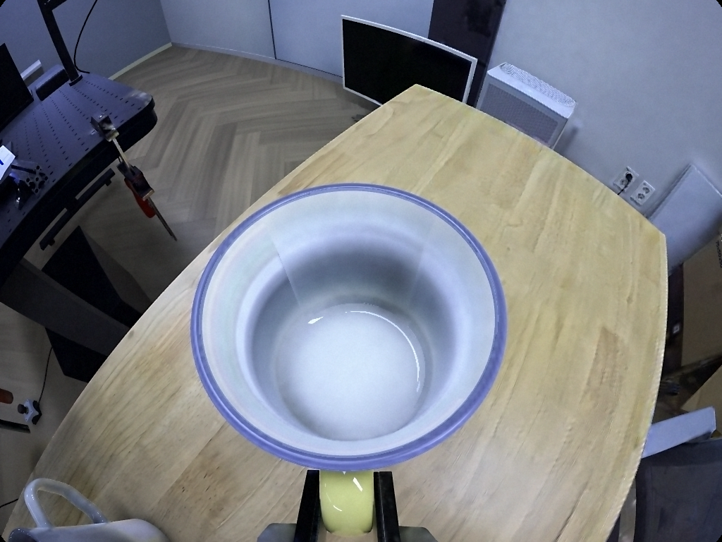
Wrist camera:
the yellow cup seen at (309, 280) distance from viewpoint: 14.5 cm
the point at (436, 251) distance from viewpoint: 11.2 cm
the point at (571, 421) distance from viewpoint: 21.3 cm
